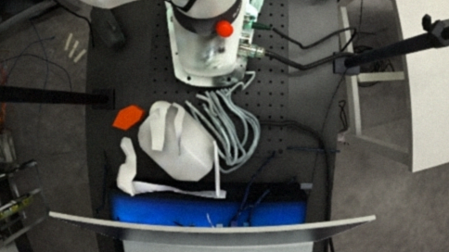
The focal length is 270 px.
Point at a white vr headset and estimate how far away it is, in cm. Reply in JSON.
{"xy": [166, 130], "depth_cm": 47.5}
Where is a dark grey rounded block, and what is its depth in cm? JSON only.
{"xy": [110, 27], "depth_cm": 51.3}
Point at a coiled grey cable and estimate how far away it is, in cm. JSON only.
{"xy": [222, 133], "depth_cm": 56.6}
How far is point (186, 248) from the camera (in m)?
0.479
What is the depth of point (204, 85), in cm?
52.1
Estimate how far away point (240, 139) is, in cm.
57.7
